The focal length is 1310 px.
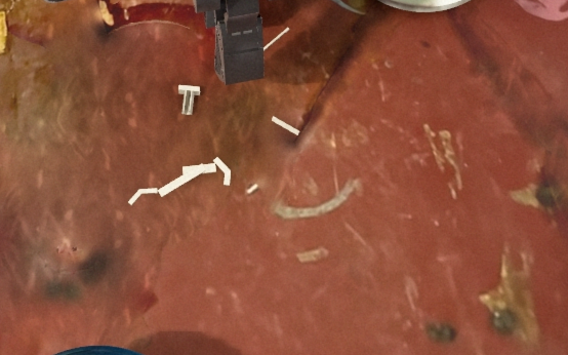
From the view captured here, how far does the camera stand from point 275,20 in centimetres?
93.1

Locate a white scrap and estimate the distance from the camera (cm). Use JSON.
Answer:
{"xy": [178, 183], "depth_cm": 88.8}

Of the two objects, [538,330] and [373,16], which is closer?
[538,330]

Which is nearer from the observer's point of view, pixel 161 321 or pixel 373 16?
pixel 161 321

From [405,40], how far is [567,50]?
117mm

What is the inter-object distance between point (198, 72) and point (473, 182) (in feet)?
0.676

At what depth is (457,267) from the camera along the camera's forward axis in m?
0.880

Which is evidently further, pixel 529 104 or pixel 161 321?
pixel 529 104

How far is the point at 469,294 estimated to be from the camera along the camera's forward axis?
87.4cm

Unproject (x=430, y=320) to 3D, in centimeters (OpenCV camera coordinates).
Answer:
(9.7, 9.5, 86.8)

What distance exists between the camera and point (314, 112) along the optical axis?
0.910 meters

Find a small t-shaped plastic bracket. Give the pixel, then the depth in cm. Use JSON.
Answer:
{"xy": [192, 89], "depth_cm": 90.3}

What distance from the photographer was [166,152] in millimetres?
897

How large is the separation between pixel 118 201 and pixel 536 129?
0.294 meters

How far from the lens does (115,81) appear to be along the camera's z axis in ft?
2.992

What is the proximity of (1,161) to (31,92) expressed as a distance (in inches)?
2.09

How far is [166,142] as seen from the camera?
900 millimetres

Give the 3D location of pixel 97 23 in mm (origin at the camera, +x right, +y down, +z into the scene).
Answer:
(-131, -109, 925)

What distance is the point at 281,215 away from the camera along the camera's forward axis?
0.886 metres
